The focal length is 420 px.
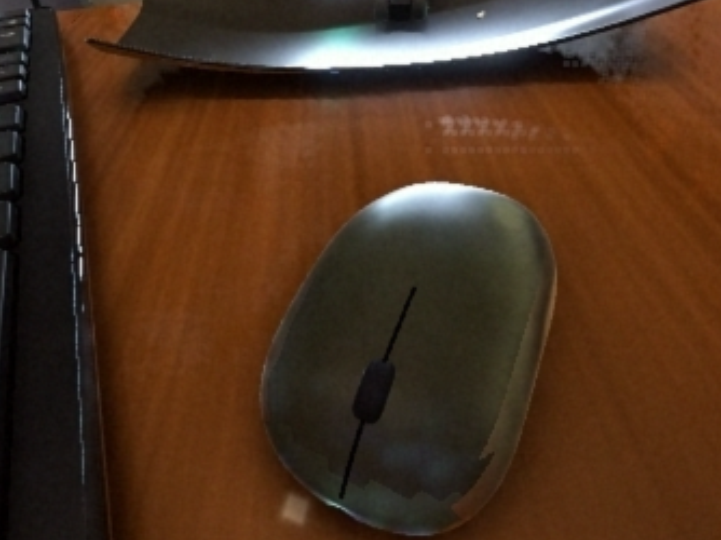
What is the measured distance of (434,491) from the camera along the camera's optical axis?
0.221 feet

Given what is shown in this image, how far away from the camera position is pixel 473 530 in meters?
0.08

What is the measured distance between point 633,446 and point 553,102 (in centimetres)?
14.0

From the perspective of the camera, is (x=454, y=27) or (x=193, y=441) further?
(x=454, y=27)

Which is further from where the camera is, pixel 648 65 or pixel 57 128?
pixel 648 65

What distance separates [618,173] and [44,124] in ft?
0.70

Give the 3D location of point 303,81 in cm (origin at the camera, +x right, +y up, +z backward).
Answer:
(-3.3, 9.0, -20.3)

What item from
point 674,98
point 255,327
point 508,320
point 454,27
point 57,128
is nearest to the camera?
point 508,320

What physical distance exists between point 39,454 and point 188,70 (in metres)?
0.21

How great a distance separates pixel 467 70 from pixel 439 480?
190mm

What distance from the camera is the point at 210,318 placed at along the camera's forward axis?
0.11 m

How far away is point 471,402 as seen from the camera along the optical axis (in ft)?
0.24

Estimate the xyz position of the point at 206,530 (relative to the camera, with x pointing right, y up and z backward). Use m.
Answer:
(-0.032, -0.051, -0.074)

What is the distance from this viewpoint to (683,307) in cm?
11.6

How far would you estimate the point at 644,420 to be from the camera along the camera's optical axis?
0.10 m

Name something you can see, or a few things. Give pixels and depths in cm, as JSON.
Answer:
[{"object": "dark computer mouse", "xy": [417, 348], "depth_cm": 7.6}, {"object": "black curved slab", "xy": [292, 39], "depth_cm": 23.2}]

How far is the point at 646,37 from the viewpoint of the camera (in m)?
0.23

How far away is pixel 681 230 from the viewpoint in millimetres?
135
